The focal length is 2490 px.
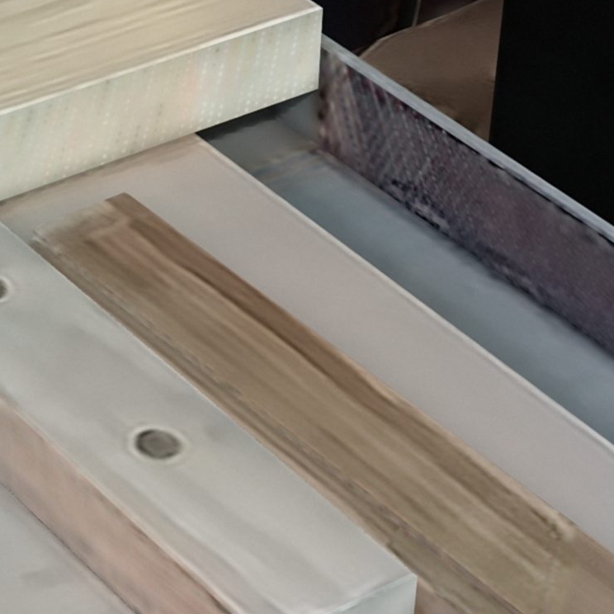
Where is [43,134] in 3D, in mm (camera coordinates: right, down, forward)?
(-69, -45, 652)

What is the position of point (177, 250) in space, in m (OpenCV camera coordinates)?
(-0.032, -0.014, 0.605)

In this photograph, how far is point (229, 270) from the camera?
1.965 feet

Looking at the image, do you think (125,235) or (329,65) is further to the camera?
(329,65)

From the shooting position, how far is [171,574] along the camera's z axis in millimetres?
487

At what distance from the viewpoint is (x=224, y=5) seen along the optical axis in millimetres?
692

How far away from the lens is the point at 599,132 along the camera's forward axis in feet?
3.47

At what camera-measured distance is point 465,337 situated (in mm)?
613

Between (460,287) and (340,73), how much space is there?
0.08 meters

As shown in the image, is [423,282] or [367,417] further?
[423,282]

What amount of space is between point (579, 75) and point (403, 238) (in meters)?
0.39

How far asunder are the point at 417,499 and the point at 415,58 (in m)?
1.56

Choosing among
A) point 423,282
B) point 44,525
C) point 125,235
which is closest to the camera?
point 44,525

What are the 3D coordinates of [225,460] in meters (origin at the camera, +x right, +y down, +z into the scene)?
(-0.017, 0.031, 0.509)

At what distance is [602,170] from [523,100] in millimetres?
51

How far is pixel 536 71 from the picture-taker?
1076mm

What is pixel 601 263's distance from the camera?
634 mm

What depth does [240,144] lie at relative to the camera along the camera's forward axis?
2.353 ft

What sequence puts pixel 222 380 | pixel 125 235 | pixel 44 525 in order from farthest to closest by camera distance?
pixel 125 235
pixel 222 380
pixel 44 525

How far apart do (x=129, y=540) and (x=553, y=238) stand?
190 mm

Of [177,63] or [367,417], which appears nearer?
[367,417]

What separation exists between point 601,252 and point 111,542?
0.18m

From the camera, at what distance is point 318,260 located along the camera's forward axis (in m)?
0.64
